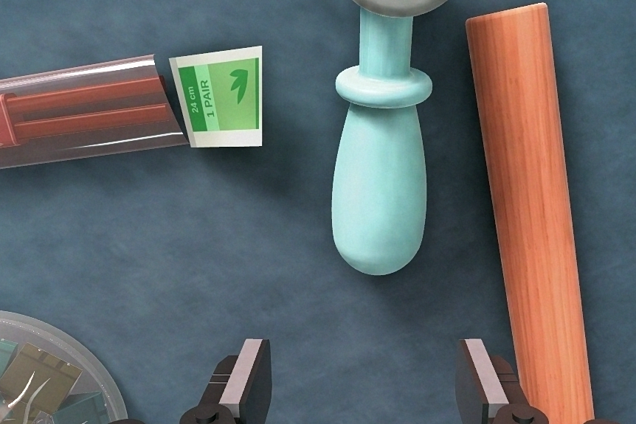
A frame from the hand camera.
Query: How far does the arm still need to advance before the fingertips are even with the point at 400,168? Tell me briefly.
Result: 1.0 cm in the pointing direction.
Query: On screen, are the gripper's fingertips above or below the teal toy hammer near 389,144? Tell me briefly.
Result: The gripper's fingertips appear below the teal toy hammer near 389,144 in the 2D image.
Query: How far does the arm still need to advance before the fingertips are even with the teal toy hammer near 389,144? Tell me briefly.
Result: 0.8 cm in the pointing direction.
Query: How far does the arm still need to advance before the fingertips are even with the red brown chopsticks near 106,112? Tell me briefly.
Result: 3.2 cm in the pointing direction.
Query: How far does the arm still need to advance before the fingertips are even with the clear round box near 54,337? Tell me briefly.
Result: 3.4 cm in the pointing direction.
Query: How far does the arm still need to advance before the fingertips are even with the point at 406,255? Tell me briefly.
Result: 1.8 cm in the pointing direction.
